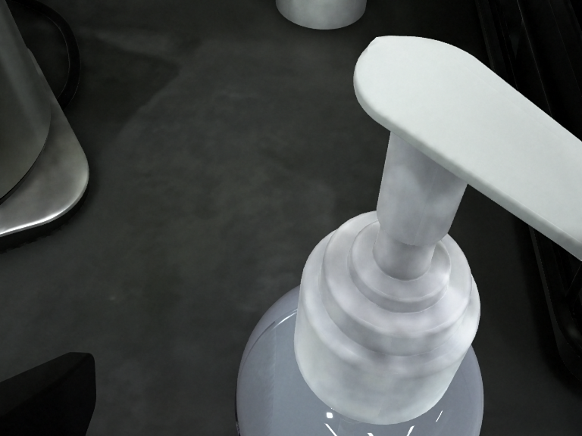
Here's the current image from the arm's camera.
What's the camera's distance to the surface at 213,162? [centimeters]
34.3
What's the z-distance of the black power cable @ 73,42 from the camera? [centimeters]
39.3
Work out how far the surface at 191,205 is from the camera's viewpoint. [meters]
0.323
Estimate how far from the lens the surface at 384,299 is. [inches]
3.2
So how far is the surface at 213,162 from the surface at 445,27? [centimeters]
20.4
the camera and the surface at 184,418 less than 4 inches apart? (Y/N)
N.
